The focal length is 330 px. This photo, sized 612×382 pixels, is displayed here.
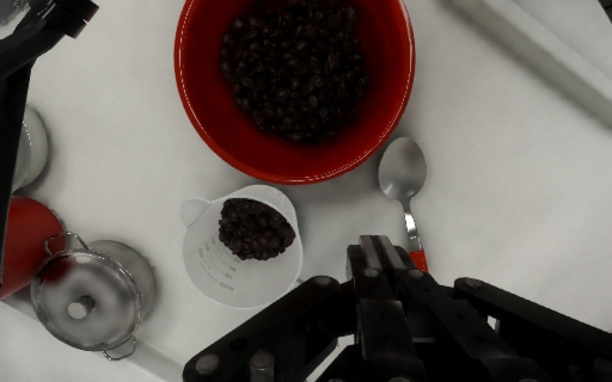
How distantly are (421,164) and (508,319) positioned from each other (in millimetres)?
189

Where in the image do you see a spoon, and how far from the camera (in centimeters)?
(393, 168), 28.2 centimeters

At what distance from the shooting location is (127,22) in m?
0.270

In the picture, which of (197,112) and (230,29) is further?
(230,29)

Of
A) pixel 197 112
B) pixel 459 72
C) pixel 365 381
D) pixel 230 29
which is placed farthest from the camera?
pixel 459 72

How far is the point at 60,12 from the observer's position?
0.212 feet

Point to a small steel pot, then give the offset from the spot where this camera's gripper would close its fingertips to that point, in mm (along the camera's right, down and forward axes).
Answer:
(144,277), offset (-180, 46, 131)

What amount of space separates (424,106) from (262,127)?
0.454 ft

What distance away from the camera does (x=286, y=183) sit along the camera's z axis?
23.7 centimetres

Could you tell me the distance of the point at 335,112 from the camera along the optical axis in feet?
0.865

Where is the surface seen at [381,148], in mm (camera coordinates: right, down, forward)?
(66, -37, 286)

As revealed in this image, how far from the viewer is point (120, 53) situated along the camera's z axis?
27.6 centimetres

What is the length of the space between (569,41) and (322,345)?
1.034 ft

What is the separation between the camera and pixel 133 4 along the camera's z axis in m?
0.267

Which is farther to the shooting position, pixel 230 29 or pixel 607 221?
pixel 607 221

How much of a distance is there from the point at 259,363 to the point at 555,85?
1.023 ft

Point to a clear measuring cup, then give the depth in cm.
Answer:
(225, 248), 28.4 cm

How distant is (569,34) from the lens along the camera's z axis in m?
0.267

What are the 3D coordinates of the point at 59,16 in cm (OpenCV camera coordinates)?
(-4.9, -3.5, 6.5)

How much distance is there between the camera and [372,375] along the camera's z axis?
68 millimetres
